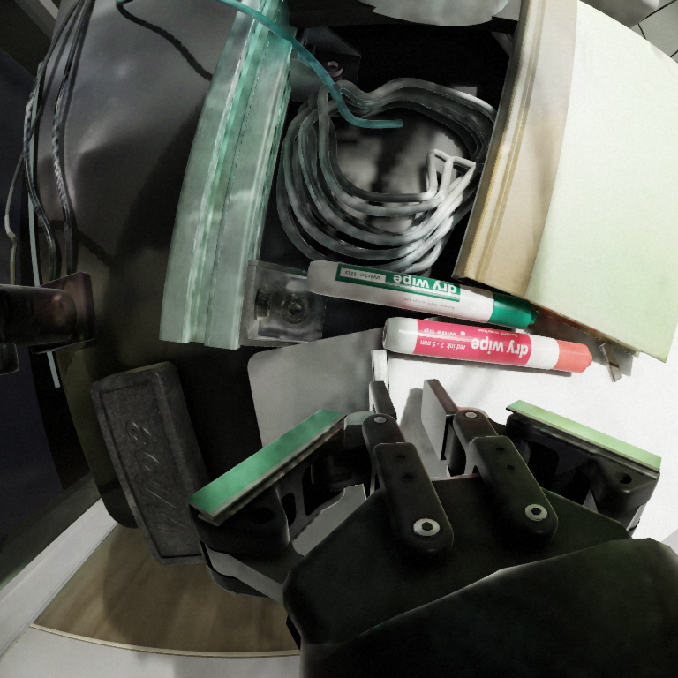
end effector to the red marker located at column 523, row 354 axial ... 0.5 centimetres
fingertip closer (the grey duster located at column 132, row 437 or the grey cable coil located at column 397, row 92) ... The grey duster
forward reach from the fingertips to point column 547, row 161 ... 1.4 centimetres
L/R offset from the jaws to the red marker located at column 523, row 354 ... 6.2 centimetres right
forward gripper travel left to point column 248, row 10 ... 3.0 centimetres
